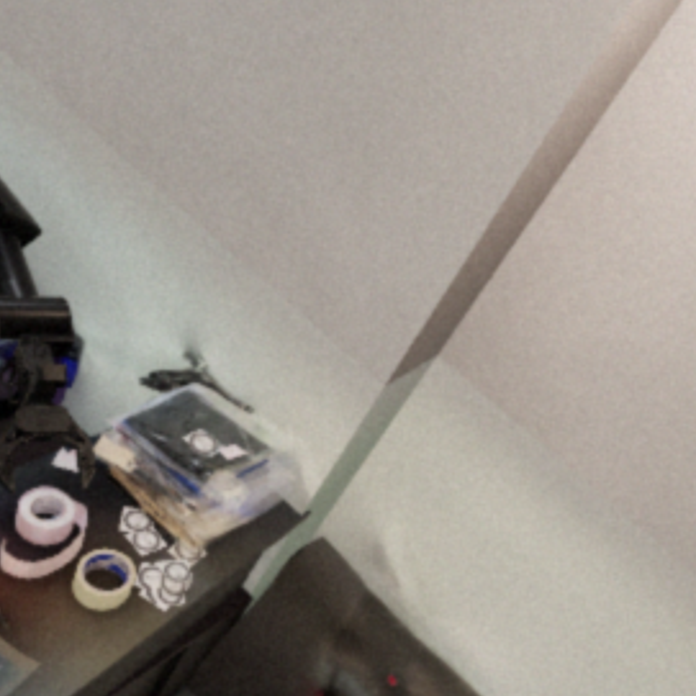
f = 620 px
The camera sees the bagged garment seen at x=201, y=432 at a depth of 122.2 centimeters.
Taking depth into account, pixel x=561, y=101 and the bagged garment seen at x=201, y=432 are 81.7 centimeters apart.
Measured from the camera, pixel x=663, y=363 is 109.3 centimeters away.
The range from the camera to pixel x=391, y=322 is 111.0 centimeters.
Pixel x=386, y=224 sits 107.6 centimeters from the camera.
